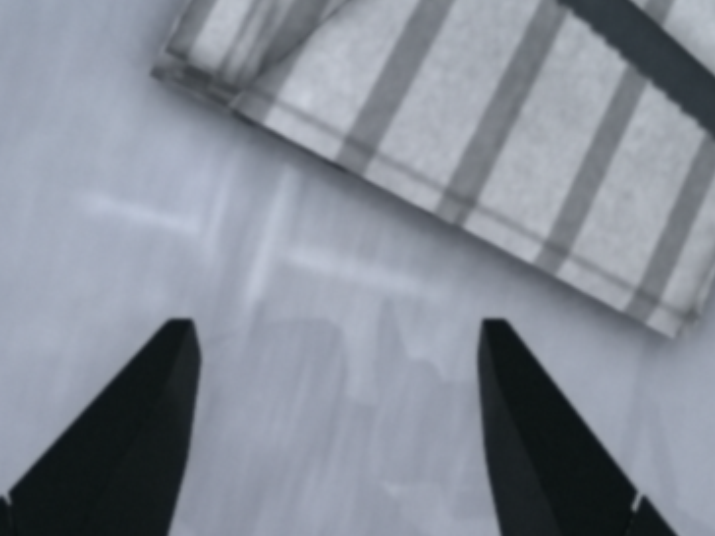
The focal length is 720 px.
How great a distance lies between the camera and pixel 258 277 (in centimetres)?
18.3

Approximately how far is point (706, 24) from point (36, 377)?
0.628ft

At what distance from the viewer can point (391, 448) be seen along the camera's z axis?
0.604 feet

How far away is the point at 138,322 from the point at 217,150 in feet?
0.16

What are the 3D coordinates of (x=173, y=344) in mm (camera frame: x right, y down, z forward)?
(-25, 10, 101)

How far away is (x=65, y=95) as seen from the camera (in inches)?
7.14

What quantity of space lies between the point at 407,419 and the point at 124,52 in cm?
11.9

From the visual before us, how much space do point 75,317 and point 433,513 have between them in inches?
3.97

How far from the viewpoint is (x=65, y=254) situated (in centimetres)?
18.1

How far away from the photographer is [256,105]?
16.2 centimetres

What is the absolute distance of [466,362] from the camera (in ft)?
0.61

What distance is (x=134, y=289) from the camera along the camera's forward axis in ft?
0.59

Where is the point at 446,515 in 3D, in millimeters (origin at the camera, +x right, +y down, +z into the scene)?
(22, 61, 184)

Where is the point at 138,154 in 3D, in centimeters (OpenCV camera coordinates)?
(-5.6, -2.9, 18.2)

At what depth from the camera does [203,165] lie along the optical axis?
0.18 m

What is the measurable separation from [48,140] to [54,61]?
2.1 centimetres

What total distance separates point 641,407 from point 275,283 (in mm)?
100

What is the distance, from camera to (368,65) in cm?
16.3
